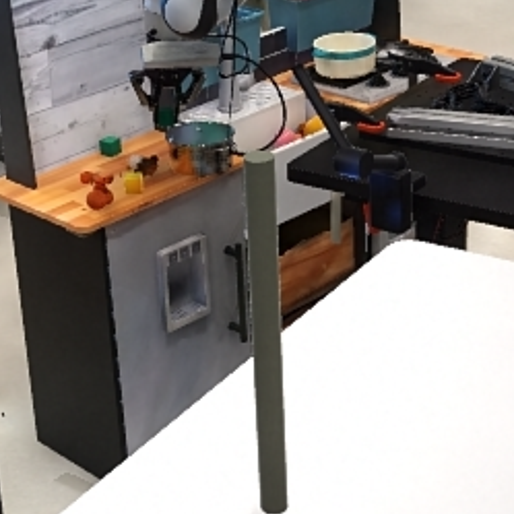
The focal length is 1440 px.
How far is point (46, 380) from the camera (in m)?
2.80
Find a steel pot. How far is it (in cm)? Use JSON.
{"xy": [186, 139], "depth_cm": 267.7}
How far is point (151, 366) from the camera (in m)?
2.65
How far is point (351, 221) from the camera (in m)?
2.94
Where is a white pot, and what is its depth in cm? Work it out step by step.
Location: (345, 65)
Opposite edges: (314, 55), (375, 55)
Span in pixels = 375 - 314 = 61 px
True span ~ 12.6 cm
Depth = focal length * true span / span in pixels = 1440 * 12.6 / 61 = 297.4 cm
